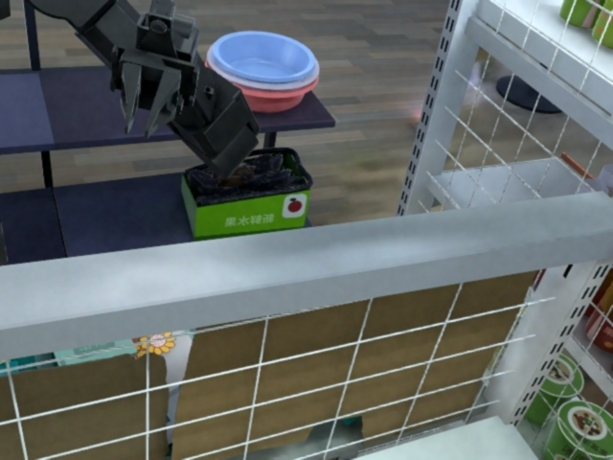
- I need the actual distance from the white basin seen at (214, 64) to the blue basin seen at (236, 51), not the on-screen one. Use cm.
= 20.6
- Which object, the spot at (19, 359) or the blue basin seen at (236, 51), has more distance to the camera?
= blue basin seen at (236, 51)
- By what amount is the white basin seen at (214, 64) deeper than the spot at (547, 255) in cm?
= 146.1
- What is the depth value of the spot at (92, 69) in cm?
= 228.7
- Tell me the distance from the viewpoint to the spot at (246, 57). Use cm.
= 235.6
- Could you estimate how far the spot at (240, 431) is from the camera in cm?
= 74.9
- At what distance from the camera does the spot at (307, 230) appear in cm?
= 61.1
